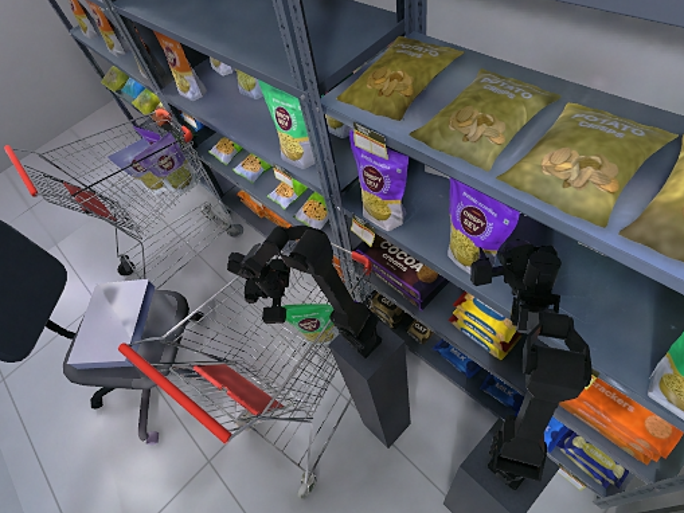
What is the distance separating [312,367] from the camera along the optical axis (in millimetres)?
1992

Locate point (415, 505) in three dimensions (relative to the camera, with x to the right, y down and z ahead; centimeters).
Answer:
(27.6, 94.6, 162.2)

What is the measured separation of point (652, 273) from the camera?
718mm

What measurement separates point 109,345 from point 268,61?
118.9 centimetres

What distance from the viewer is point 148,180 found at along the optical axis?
6.691 ft

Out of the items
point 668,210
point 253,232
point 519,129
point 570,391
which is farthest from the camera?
point 253,232

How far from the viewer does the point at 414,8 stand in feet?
3.838

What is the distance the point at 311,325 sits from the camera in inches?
54.02

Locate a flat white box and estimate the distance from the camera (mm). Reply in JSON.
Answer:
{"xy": [114, 312], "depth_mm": 1665}

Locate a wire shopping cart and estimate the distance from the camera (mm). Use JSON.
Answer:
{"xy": [243, 395], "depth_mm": 1246}

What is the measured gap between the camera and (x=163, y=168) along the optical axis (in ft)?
6.373

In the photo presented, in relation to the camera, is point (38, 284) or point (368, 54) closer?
point (368, 54)

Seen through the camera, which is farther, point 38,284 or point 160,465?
point 160,465

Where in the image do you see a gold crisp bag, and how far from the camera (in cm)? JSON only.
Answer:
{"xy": [562, 172], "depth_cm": 80.5}

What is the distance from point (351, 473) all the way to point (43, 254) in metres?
1.492

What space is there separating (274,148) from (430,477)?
139.6 cm

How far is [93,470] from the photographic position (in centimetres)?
185.6

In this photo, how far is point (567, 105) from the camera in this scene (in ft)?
3.066

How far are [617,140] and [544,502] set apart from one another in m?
1.364

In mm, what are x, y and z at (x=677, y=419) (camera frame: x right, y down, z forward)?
(682, 334, 913)
